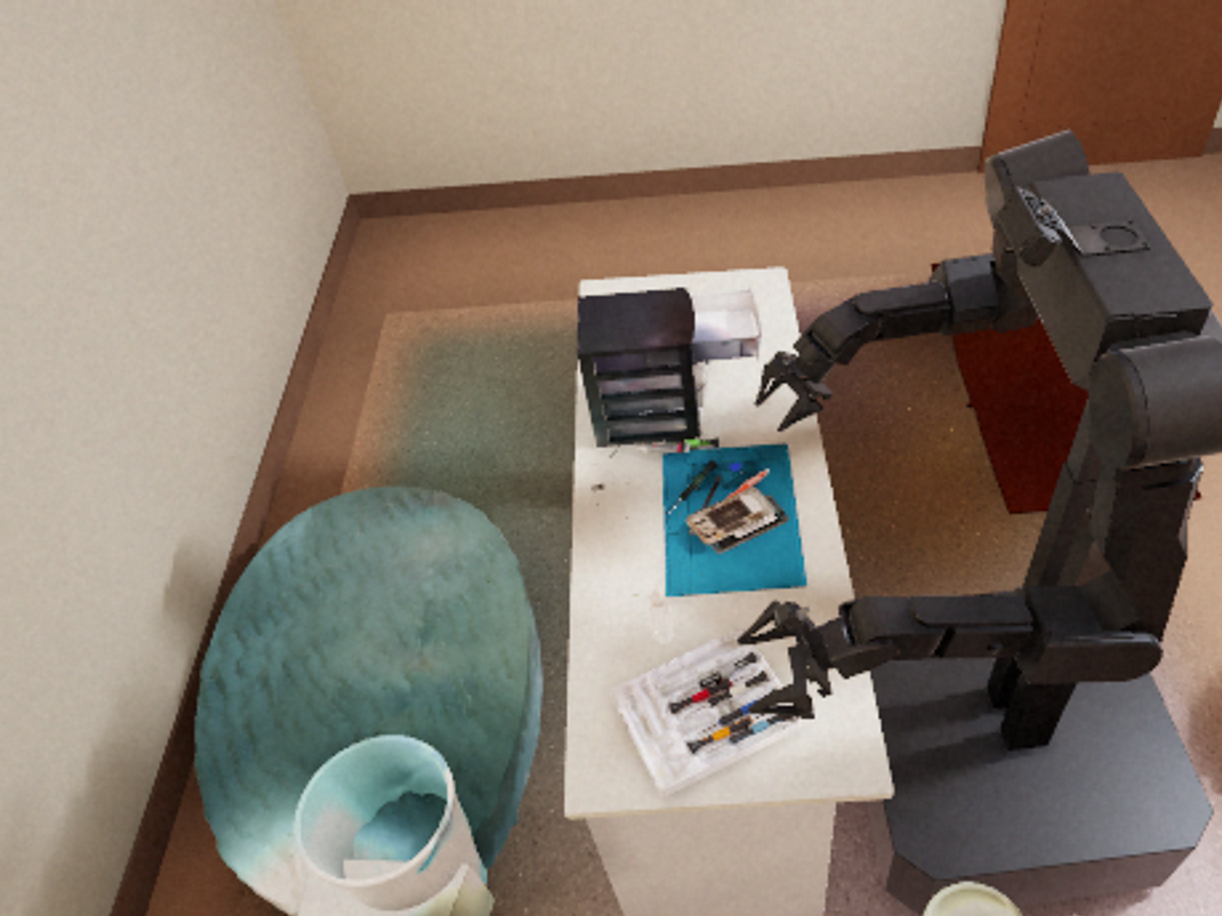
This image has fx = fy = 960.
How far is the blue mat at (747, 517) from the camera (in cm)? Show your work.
Actual size ≈ 23.4 cm
Edge pixels: (662, 524), (798, 514)
Apparent size = √((798 − 662)² + (524 − 514)²) = 136 px
Distance = focal length × actual size / apparent size = 960 × 23.4 / 136 = 165.2 cm
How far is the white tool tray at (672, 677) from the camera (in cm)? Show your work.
Actual size ≈ 23.5 cm
Edge pixels: (633, 744), (774, 674)
Apparent size = √((774 − 633)² + (744 − 674)²) = 157 px
Distance = focal length × actual size / apparent size = 960 × 23.5 / 157 = 143.7 cm
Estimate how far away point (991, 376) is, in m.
2.90
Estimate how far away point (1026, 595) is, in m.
1.20
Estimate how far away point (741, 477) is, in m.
1.71
